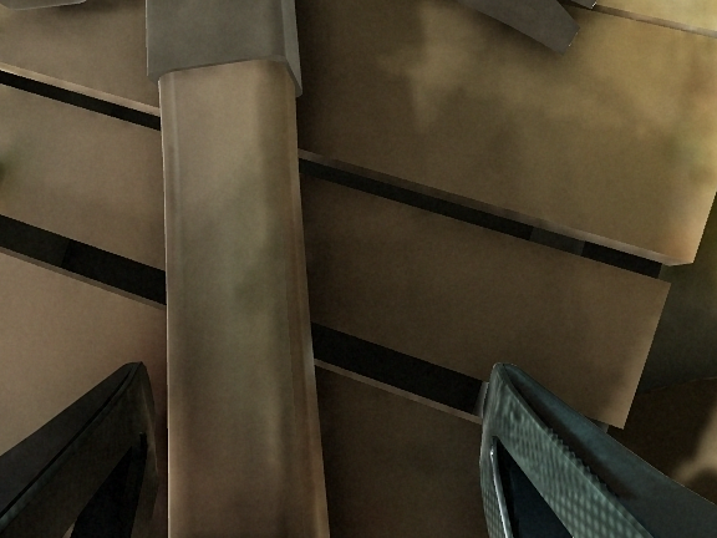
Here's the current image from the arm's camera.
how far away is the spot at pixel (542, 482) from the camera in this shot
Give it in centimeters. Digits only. 7.6
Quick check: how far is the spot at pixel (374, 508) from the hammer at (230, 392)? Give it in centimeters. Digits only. 5.0
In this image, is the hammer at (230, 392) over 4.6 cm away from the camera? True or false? true
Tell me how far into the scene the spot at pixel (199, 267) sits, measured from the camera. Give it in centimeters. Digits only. 11.2
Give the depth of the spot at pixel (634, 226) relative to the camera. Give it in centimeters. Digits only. 13.4
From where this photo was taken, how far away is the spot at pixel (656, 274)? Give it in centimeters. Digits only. 14.3
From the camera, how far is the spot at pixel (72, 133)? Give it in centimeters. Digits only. 15.4
